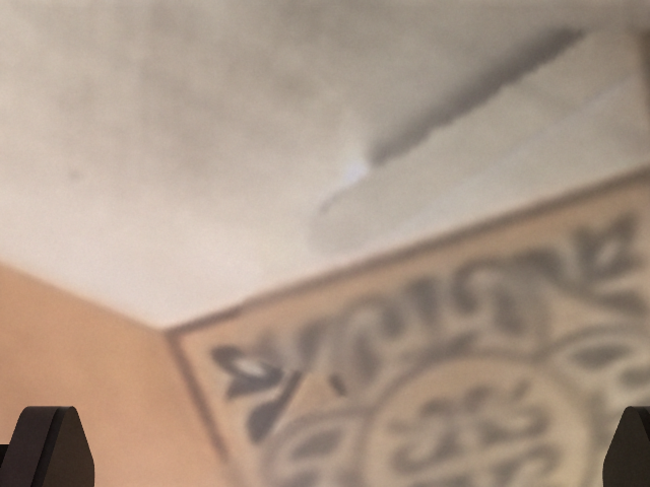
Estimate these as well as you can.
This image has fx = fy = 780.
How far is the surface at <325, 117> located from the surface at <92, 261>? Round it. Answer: The distance is about 6 centimeters.
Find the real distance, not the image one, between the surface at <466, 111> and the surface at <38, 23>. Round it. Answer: ~9 centimeters
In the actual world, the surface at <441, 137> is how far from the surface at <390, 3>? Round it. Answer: The distance is about 3 centimeters.
